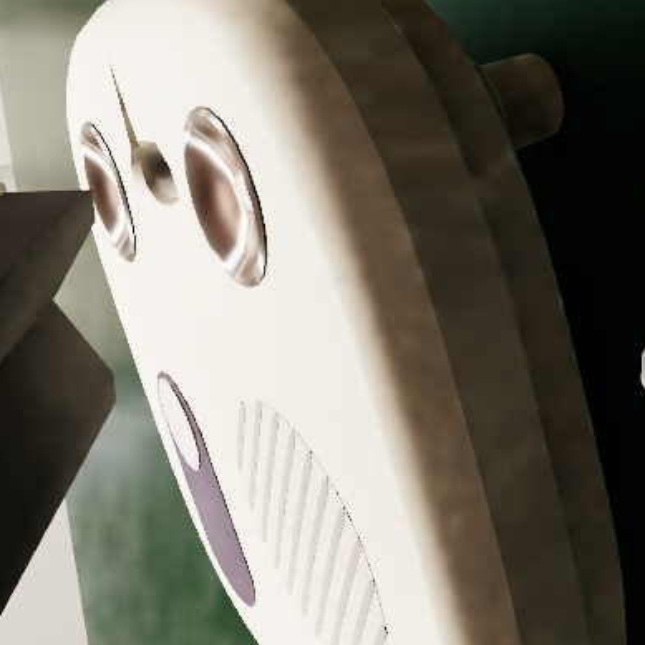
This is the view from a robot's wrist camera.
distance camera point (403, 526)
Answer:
13.6 centimeters
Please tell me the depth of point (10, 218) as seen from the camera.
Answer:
10.7 centimeters
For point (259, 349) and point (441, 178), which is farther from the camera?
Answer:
point (259, 349)
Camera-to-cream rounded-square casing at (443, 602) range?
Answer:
13.6 centimeters
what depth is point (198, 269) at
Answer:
16.6 centimeters
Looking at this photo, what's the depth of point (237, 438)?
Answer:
17.5 centimeters
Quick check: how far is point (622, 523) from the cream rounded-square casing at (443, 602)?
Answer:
3.7 centimeters
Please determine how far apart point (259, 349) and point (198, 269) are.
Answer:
1.6 centimeters
